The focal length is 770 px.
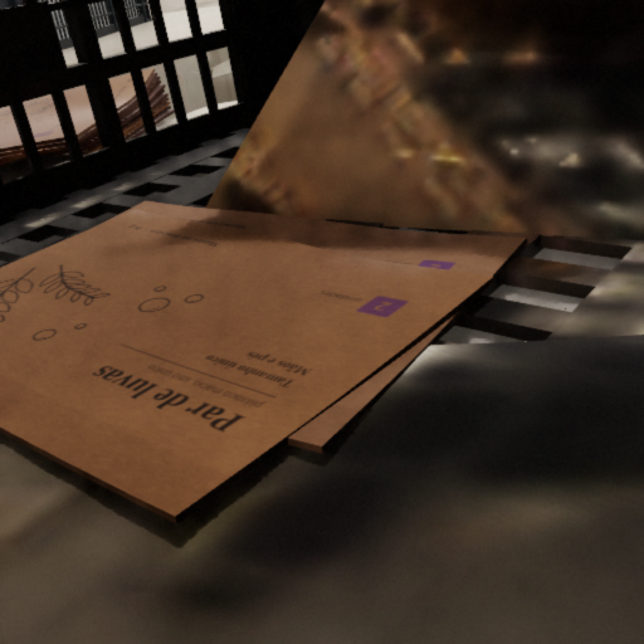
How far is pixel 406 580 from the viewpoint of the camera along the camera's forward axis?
0.132m

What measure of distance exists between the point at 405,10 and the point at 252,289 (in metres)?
0.145

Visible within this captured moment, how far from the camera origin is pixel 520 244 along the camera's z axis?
253 mm

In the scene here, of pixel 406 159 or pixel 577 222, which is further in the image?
pixel 406 159

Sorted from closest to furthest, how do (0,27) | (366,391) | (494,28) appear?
(366,391) → (494,28) → (0,27)

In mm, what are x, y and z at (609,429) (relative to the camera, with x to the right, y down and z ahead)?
(61, 23, 162)

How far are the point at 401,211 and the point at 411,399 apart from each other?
0.418 feet

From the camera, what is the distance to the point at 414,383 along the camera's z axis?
0.613ft

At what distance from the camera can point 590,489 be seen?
0.147 meters

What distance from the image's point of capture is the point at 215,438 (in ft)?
0.561

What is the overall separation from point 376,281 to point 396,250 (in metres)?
0.029

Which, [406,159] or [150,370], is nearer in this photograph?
[150,370]

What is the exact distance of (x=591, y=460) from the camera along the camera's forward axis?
0.505 ft

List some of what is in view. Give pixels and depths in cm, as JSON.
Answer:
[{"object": "kraft envelope", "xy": [110, 325], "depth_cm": 23.5}]

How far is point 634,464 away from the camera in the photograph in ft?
0.496

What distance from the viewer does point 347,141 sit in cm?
31.1

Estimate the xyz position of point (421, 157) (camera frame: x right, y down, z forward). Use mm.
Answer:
(38, -63, 294)

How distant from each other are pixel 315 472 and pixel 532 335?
82 millimetres
